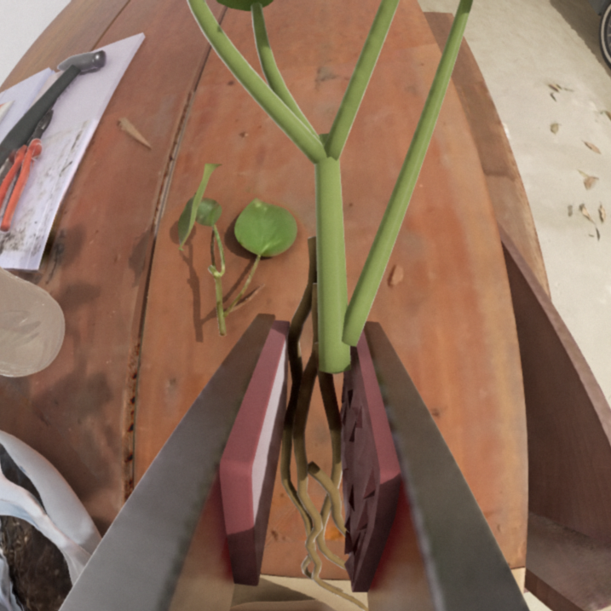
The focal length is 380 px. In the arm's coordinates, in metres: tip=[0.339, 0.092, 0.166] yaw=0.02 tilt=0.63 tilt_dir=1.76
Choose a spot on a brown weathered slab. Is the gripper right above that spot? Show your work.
Brown weathered slab: pixel (592, 603)
Spot straight below the gripper: (344, 417)
Error right in the image ~ 0.190 m
Error up in the image ~ -0.142 m
Image right, in the arm's axes = (cos(yaw), sin(yaw)) = (cos(0.02), sin(0.02)) = (1.000, 0.020)
Image up, in the arm's axes = (-sin(yaw), cos(yaw)) = (-0.020, 1.000)
Move = error right * image right + error up * image up = 0.190 * (1.000, 0.020) + (-0.142) * (-0.020, 1.000) = (0.193, -0.138) m
Target = tip + move = (0.339, 0.092) + (0.193, -0.138) = (0.532, -0.046) m
Length of the move = sqrt(0.193**2 + (-0.138)**2) = 0.237 m
Lined up (within 0.02 m)? 0.237 >= 0.02, so no
